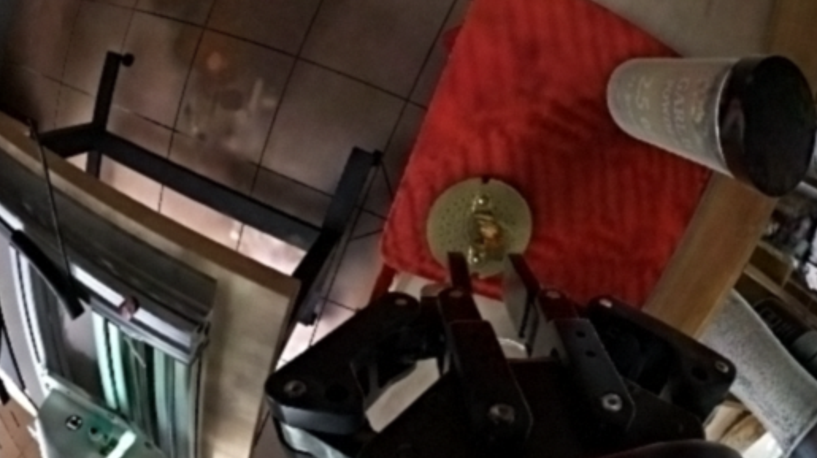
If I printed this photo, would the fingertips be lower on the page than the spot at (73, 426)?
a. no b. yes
a

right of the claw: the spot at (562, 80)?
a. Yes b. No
a

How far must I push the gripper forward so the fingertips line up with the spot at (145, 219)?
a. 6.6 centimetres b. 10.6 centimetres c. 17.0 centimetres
b

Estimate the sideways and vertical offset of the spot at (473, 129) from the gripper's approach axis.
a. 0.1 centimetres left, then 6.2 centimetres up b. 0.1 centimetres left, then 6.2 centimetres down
a

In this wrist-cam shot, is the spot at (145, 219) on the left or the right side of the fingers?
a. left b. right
a

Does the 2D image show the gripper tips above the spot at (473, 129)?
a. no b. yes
a

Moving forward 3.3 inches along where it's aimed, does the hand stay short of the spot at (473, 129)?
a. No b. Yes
a

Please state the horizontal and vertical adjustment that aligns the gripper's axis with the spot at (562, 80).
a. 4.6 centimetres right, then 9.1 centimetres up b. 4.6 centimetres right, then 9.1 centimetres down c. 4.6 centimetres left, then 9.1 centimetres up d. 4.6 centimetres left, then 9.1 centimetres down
a

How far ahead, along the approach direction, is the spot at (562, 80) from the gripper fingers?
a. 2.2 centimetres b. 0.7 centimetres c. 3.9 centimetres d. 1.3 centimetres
c

